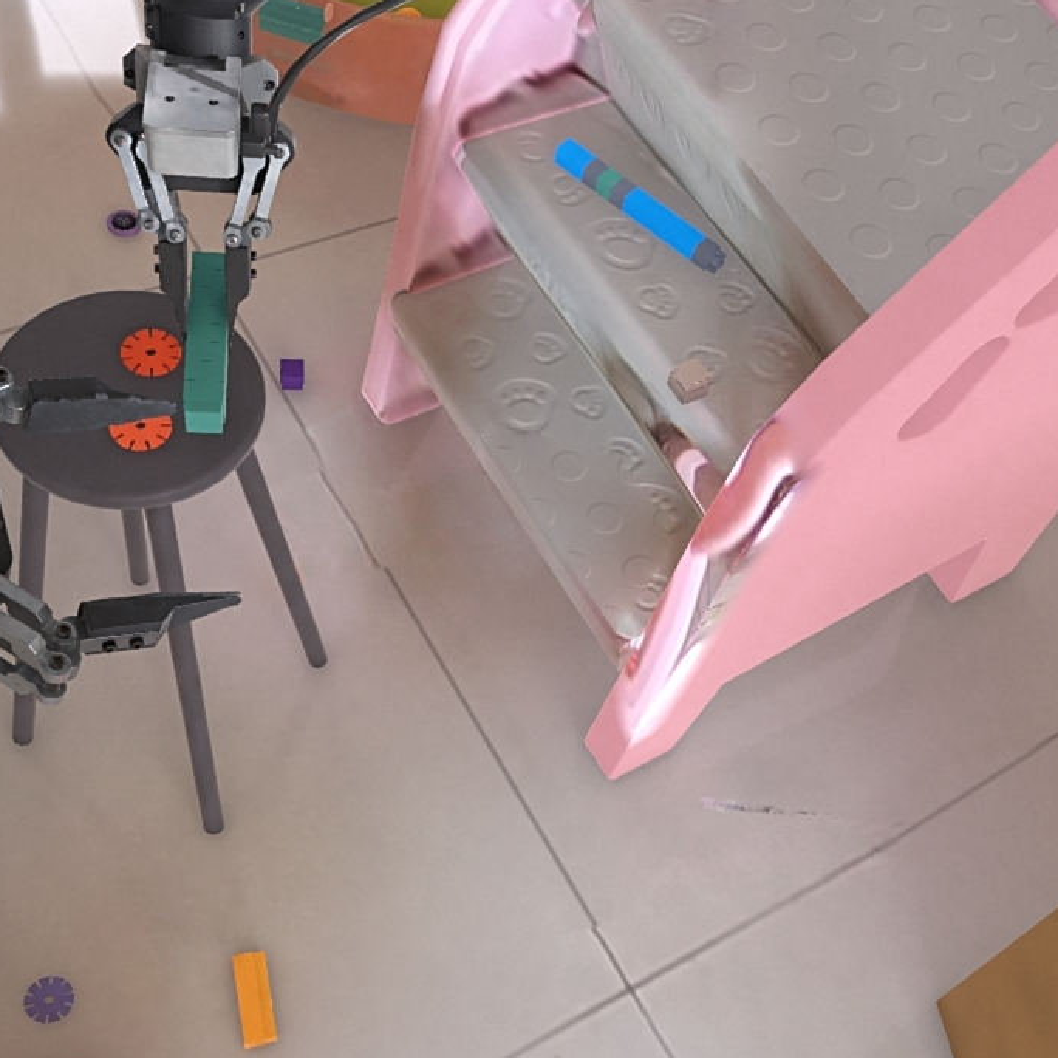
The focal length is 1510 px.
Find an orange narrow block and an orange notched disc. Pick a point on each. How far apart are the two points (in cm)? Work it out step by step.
Orange narrow block: pixel (255, 973), depth ≈ 109.4 cm
Orange notched disc: pixel (164, 345), depth ≈ 88.0 cm
Gap in the image plane ≈ 42.1 cm
Depth gap = 109.4 − 88.0 = 21.4 cm
Straight-line distance = √(gap in the image plane² + depth gap²) = √(42.1² + 21.4²) = 47.2 cm
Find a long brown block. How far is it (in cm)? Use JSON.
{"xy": [1040, 1041], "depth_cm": 105.2}
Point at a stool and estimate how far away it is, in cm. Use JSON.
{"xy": [144, 486], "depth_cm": 83.3}
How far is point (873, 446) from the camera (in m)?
0.947
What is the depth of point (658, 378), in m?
1.040
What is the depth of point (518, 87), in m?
1.101
